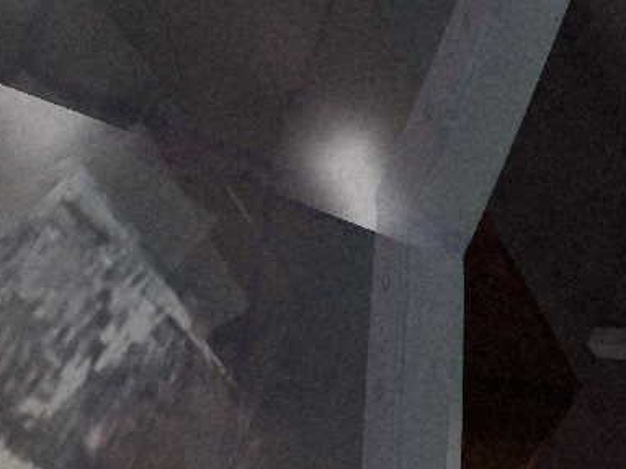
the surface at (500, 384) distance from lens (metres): 0.608
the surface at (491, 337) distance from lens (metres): 0.585
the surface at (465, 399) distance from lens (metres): 0.618
